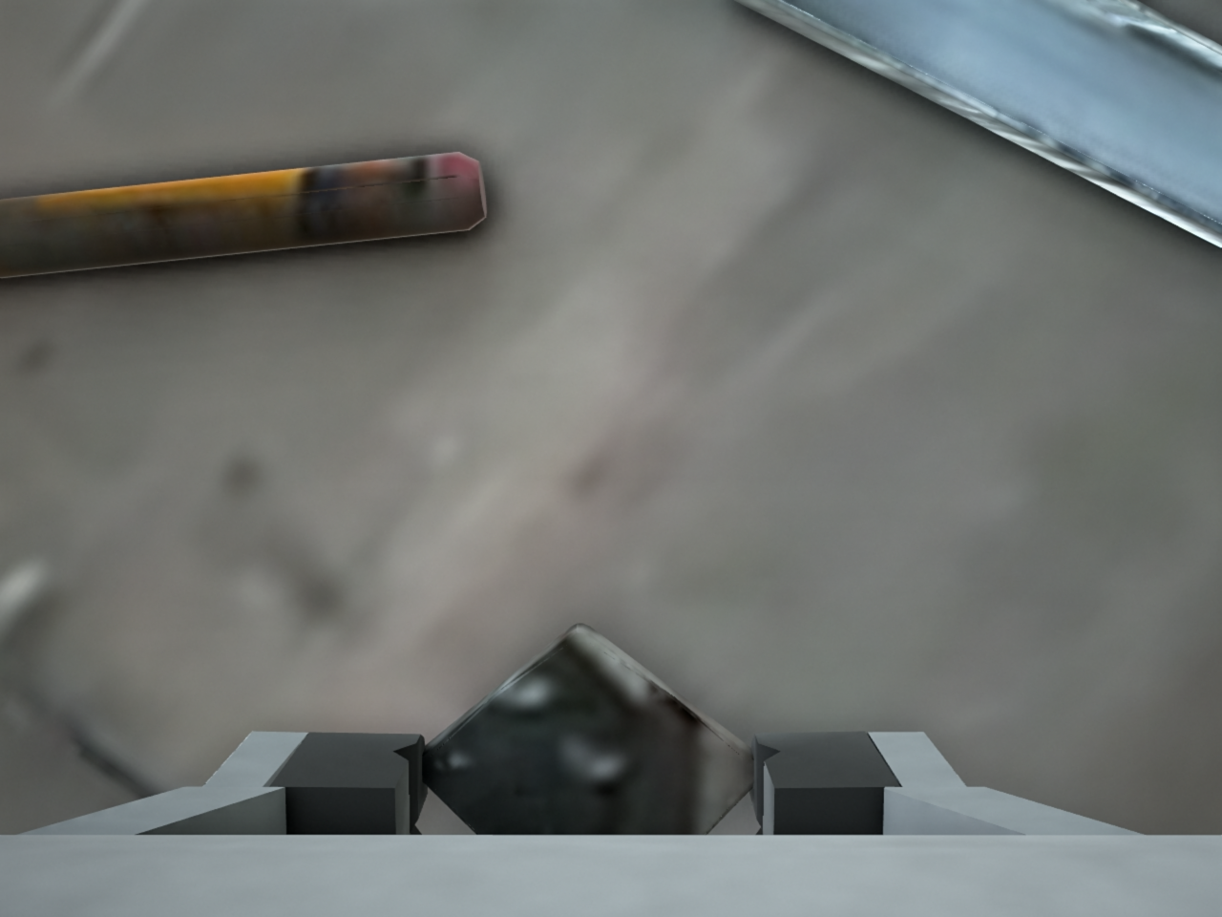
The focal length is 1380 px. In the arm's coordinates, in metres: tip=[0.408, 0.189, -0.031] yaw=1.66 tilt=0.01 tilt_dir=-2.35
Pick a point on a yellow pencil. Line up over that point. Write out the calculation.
Yellow pencil: pixel (149, 233)
Spot straight below the gripper: (595, 703)
Error right in the image ≈ -0.046 m
Error up in the image ≈ 0.053 m
Image right, in the arm's axes = (cos(yaw), sin(yaw)) = (cos(1.66), sin(1.66)) = (-0.089, 0.996)
Image up, in the arm's axes = (-sin(yaw), cos(yaw)) = (-0.996, -0.089)
Move = error right × image right + error up × image up = -0.046 × (-0.089, 0.996) + 0.053 × (-0.996, -0.089) = (-0.049, -0.051) m
Goal = tip + move = (0.408, 0.189) + (-0.049, -0.051) = (0.359, 0.138) m
Length of the move = √((-0.049)² + (-0.051)²) = 0.071 m
Lined up to begin with (within 0.02 m)? 0.071 ≥ 0.02, so no
